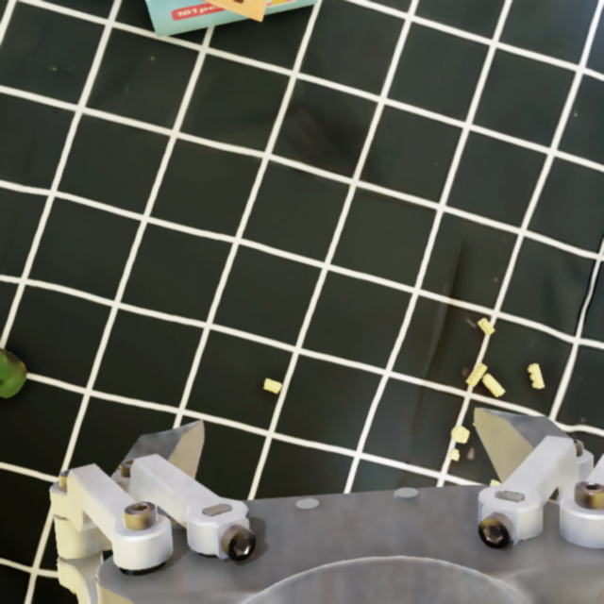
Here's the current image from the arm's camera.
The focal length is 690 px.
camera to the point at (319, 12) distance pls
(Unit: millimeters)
329 mm
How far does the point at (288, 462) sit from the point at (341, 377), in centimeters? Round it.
5 cm
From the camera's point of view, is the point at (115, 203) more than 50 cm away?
no
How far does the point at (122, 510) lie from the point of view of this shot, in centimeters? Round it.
12 cm
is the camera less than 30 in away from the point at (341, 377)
yes
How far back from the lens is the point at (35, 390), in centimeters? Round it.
32 cm
